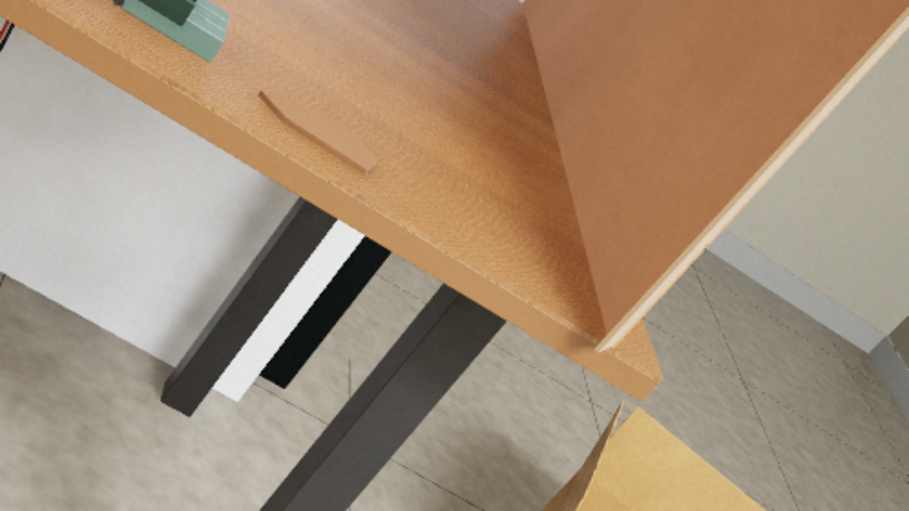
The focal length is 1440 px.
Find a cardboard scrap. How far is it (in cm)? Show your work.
Position in the image: (292, 115)
Endpoints: (262, 91), (375, 164)
Span in the image = sqrt((375 - 262)^2 + (164 - 91)^2) = 135 px
Actual span: about 10.1 cm
Depth = focal length * actual span / span in the image = 1440 * 10.1 / 135 = 107.7 cm
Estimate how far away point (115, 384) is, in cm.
202.3
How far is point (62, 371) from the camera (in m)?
1.972
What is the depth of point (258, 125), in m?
1.019
